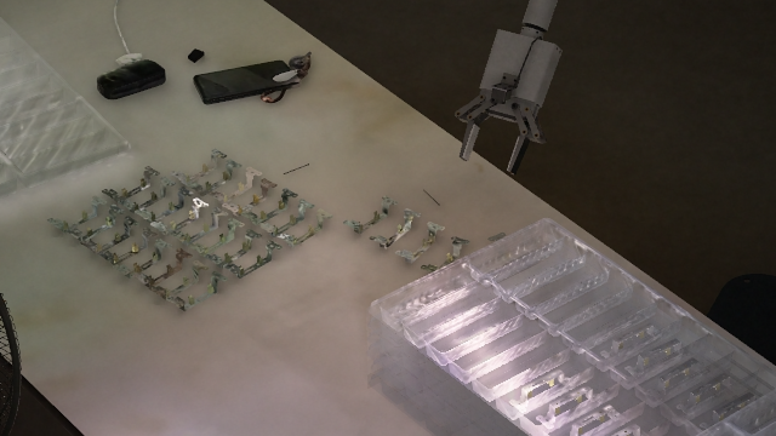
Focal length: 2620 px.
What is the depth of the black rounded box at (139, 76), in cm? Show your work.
Actual span ≈ 12.1 cm
Edges: (98, 90), (163, 68)
Apparent span = √((163 − 98)² + (90 − 68)²) = 69 px
Depth = focal length × actual span ÷ apparent span = 2620 × 12.1 ÷ 69 = 459.4 cm
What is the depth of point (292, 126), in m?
4.463
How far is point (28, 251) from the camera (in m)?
4.177
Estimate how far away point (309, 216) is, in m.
4.250
